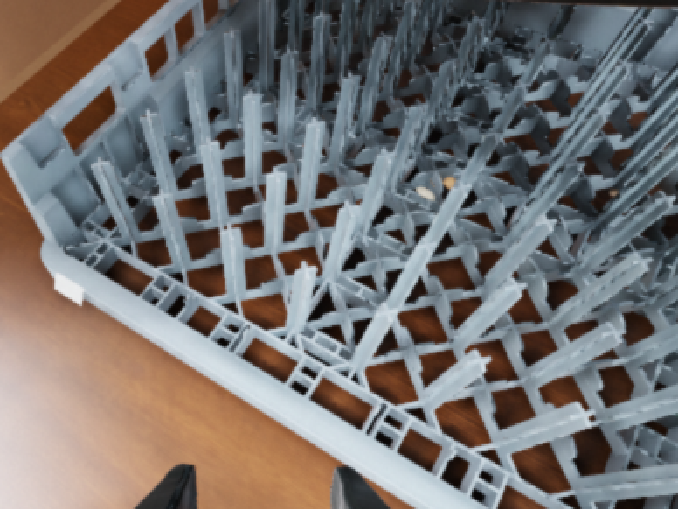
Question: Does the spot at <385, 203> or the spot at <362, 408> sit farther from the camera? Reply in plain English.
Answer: Looks like the spot at <385, 203>.

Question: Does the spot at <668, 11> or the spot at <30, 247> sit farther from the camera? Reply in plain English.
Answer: Looks like the spot at <668, 11>.

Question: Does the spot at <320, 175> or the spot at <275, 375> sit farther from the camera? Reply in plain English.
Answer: Looks like the spot at <320, 175>.

